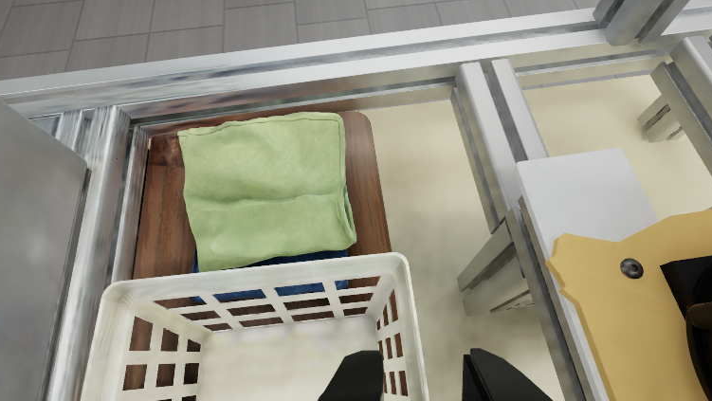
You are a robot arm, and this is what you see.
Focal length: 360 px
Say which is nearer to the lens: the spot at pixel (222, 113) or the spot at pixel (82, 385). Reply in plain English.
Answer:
The spot at pixel (82, 385) is the nearer one.
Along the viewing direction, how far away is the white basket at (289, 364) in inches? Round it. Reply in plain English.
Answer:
The depth is 8in.
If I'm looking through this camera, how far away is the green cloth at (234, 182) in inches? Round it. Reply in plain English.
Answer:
About 10in.
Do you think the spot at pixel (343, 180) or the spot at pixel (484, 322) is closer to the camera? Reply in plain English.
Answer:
The spot at pixel (343, 180), by the look of it.
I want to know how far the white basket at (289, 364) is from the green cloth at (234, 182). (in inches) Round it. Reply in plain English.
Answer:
approx 5in
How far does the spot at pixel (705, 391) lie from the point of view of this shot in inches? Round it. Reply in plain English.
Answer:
About 5in.
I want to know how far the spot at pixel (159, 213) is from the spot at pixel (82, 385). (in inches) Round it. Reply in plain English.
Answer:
The distance is about 4in.
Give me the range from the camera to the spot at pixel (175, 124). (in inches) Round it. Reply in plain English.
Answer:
Somewhere near 11in.
